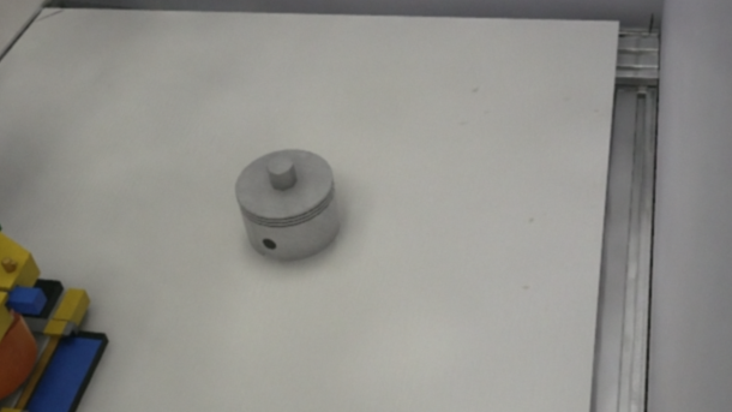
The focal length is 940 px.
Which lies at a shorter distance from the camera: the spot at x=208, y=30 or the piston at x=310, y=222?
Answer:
the piston at x=310, y=222
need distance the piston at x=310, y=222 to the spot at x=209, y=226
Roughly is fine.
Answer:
12 centimetres
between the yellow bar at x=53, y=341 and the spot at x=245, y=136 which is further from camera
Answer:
the spot at x=245, y=136
